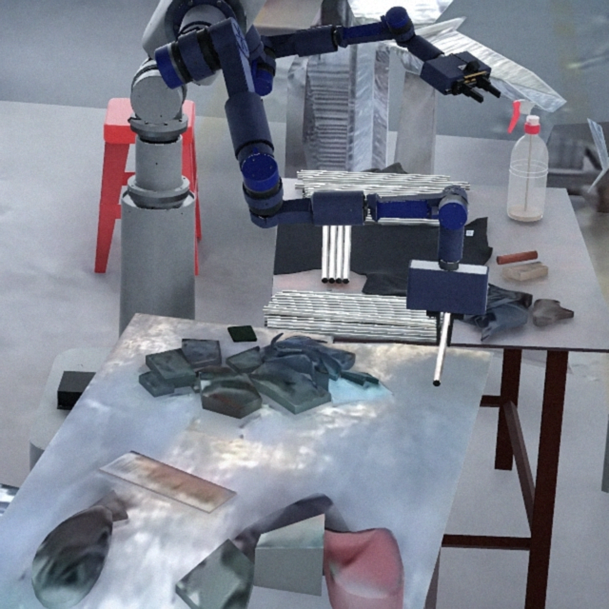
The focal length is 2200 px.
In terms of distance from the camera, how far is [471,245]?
4.91 m

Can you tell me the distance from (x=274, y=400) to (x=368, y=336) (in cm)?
36.6

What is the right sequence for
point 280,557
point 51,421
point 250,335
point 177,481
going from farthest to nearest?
point 51,421, point 250,335, point 177,481, point 280,557

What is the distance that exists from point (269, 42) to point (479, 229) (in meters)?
0.72

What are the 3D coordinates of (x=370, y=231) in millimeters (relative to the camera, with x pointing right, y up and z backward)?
(149, 164, -4959)

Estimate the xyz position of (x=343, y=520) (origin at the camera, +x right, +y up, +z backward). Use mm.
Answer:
(65, -365, -3724)

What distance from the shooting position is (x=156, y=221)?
15.518ft

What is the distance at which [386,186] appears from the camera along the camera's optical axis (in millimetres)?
5124

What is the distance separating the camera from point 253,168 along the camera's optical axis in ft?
13.00

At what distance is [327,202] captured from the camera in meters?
4.02

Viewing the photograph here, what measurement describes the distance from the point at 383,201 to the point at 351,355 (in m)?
0.40

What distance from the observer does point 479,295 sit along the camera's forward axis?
13.475 ft

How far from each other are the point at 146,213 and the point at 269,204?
0.78 meters

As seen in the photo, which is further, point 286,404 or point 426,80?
point 426,80

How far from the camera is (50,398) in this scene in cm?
499.0

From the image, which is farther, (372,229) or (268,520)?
(372,229)

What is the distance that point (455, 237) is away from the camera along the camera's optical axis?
4.07 meters

